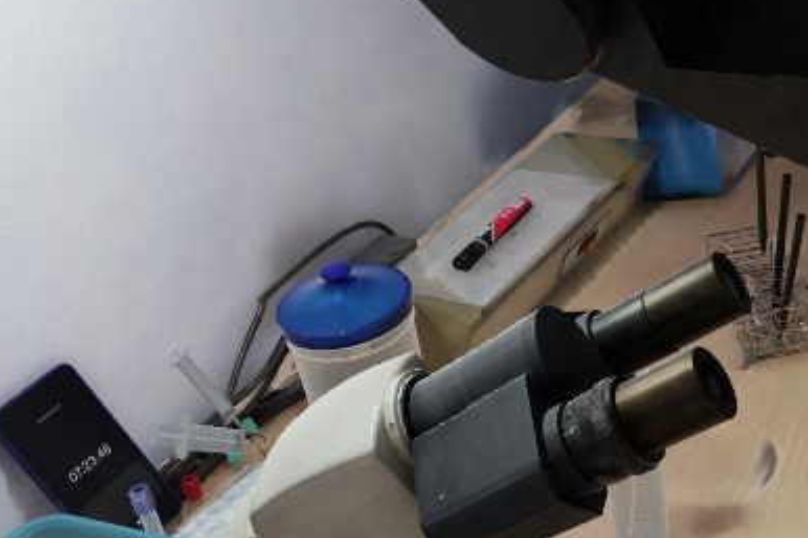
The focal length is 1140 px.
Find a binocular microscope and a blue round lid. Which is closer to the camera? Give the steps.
Binocular microscope: at (509, 419), depth ≈ 41.8 cm
Blue round lid: at (327, 319), depth ≈ 90.0 cm
Compare the depths: 41.8 < 90.0
Closer to the camera: binocular microscope
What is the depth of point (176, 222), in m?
1.00
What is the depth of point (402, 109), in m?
1.26
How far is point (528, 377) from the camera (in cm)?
42.2
